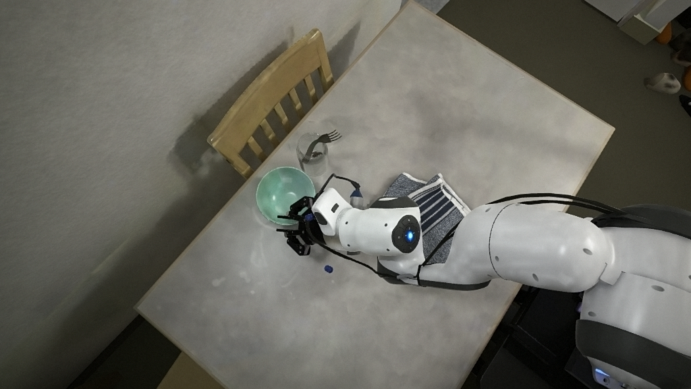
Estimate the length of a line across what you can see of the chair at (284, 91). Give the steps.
Physical span ≈ 41.4 cm
Endpoints: (224, 159), (325, 47)
Span in the image = √((325 - 224)² + (159 - 47)²) = 151 px
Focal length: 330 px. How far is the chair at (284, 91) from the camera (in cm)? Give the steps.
Depth = focal length × physical span / span in the image = 330 × 41.4 / 151 = 90.5 cm
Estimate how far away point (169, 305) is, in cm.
80.9
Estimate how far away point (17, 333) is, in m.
0.86
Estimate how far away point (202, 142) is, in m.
0.94
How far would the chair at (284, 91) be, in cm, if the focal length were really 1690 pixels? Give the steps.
Depth = focal length × physical span / span in the image = 1690 × 41.4 / 151 = 463.4 cm
